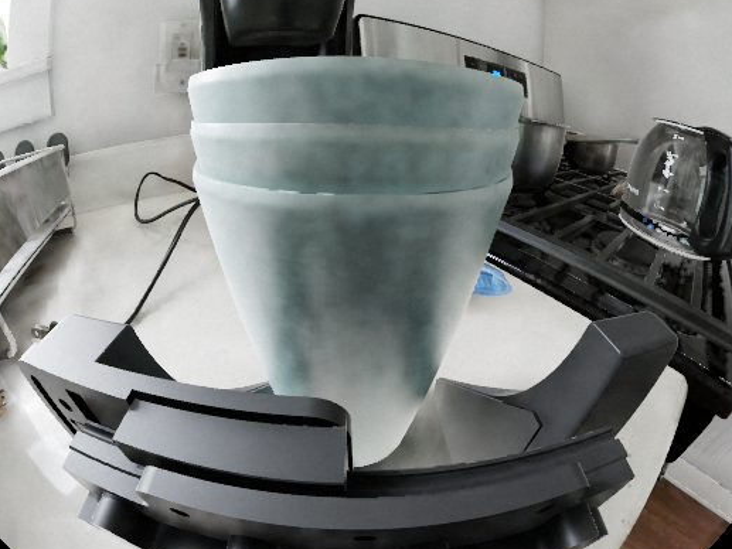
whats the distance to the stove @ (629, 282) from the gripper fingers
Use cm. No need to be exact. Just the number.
22

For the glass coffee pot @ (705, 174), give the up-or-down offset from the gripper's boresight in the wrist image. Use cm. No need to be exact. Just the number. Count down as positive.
-10

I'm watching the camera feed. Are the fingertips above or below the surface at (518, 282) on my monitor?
Below

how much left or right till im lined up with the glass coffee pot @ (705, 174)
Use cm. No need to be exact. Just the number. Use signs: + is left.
-34

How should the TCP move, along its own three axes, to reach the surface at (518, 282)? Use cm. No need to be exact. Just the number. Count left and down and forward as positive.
(-14, 2, 12)

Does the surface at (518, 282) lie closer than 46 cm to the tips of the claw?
Yes

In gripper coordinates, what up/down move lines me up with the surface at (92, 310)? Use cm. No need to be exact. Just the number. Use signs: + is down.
1

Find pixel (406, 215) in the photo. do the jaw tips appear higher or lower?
Lower

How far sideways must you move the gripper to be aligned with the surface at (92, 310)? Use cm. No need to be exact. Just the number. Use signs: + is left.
22

